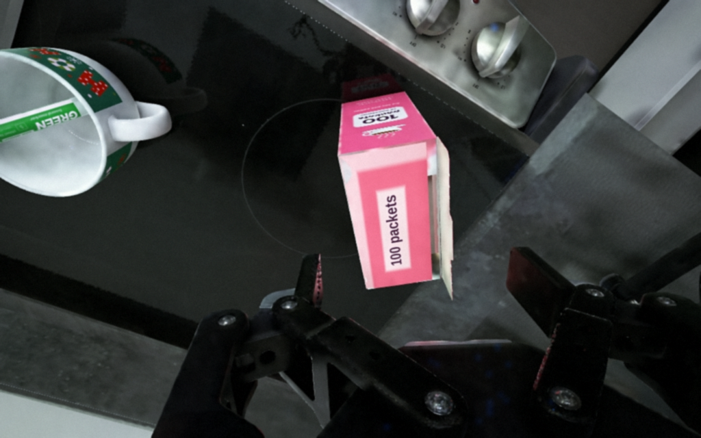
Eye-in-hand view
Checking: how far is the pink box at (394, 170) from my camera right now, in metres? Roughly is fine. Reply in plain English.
The estimated depth of the pink box at (394, 170) from the camera is 0.24 m.
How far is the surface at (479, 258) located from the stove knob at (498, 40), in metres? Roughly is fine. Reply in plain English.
The stove knob at (498, 40) lies at a distance from the surface at (479, 258) of about 0.27 m.
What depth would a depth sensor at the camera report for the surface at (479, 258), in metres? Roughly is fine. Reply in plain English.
The camera is separated from the surface at (479, 258) by 0.48 m.
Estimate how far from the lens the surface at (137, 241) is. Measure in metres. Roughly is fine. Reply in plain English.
The surface at (137, 241) is at a depth of 0.45 m.
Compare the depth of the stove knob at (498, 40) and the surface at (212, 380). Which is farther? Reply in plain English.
Between the stove knob at (498, 40) and the surface at (212, 380), the one lying at greater depth is the stove knob at (498, 40).
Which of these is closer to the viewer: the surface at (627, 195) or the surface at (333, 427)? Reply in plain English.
Of the two, the surface at (627, 195) and the surface at (333, 427), the one nearest the camera is the surface at (333, 427).
